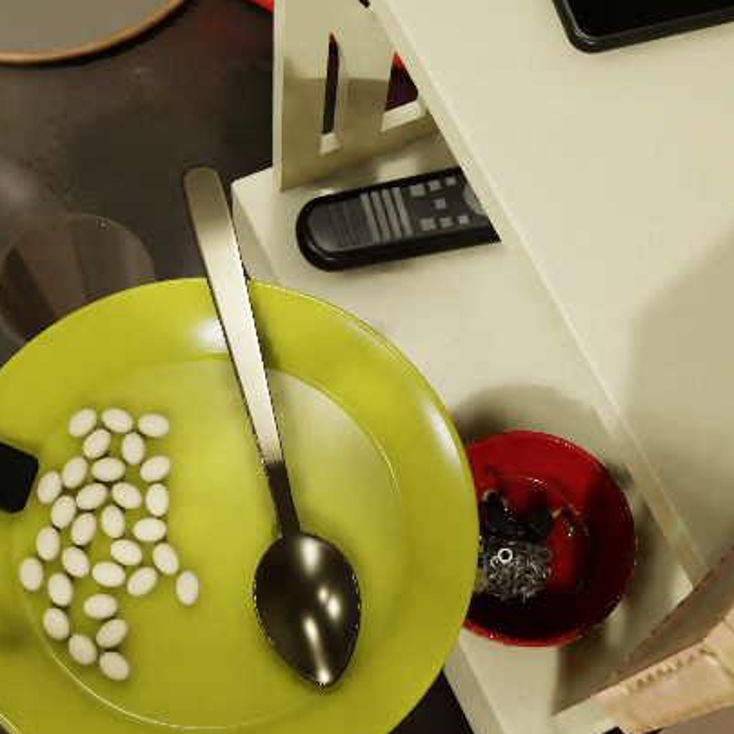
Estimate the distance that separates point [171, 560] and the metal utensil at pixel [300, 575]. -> ~4.6 cm
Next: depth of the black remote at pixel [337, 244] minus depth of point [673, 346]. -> ~33.0 cm
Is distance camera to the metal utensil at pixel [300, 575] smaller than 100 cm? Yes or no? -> yes
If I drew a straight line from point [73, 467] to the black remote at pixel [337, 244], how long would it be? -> ~36.7 cm
